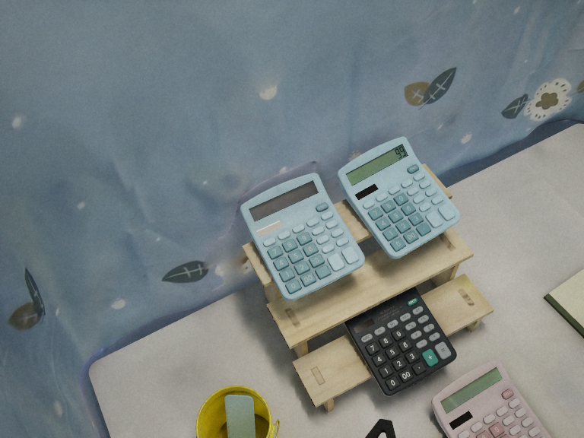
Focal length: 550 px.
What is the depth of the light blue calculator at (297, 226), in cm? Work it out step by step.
Physical span ≈ 15.1 cm
Edges: (276, 185), (327, 284)
Span in the image = √((327 - 276)² + (284 - 185)²) = 111 px
Depth = focal length × physical span / span in the image = 550 × 15.1 / 111 = 74.8 cm
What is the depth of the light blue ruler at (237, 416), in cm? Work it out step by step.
Physical span ≈ 3.9 cm
Edges: (225, 417), (254, 415)
Span in the image = √((254 - 225)² + (417 - 415)²) = 29 px
Depth = focal length × physical span / span in the image = 550 × 3.9 / 29 = 74.0 cm
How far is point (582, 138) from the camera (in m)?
1.05
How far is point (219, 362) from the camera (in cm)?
84.4
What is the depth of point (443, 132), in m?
0.90
